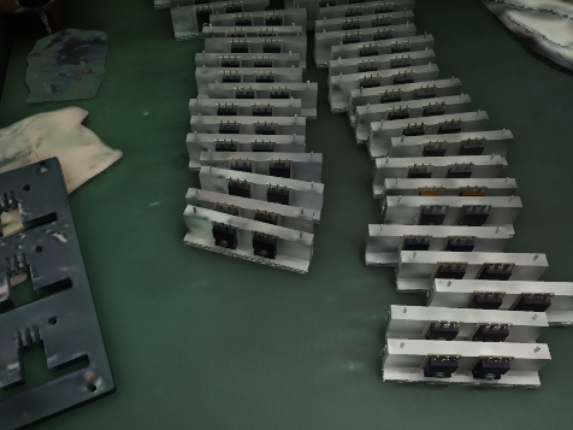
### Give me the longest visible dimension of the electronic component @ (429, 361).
0.096 m.

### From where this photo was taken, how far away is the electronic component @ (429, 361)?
0.320 m.

